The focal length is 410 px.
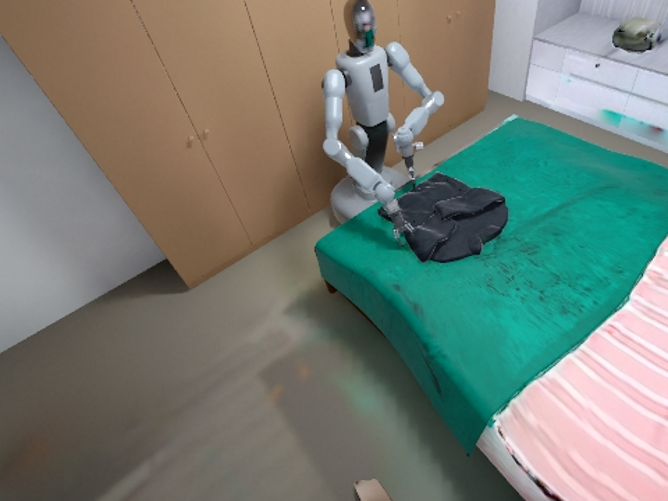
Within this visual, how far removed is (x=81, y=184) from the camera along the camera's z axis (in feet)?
8.506

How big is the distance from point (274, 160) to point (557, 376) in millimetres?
2033

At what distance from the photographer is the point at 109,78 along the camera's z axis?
1.983 m

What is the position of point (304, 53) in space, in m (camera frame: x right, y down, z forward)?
(-0.165, -1.152, 2.441)

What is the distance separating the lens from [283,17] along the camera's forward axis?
226.4 centimetres

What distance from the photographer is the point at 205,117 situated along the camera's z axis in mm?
2321

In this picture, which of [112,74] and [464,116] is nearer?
[112,74]

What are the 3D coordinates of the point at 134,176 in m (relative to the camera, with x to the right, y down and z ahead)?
(-1.036, -0.391, 2.279)

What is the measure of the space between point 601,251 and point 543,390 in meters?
0.803

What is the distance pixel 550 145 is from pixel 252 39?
182.9 centimetres

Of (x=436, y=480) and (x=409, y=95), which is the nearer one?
(x=436, y=480)

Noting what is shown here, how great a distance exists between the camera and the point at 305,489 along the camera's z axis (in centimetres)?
192.6

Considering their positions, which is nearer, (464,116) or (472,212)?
(472,212)

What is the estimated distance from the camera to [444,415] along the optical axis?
1.725 meters

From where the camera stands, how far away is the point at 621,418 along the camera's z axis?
1352mm

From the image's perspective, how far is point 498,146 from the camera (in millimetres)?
2498

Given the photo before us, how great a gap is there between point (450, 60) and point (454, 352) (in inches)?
96.76
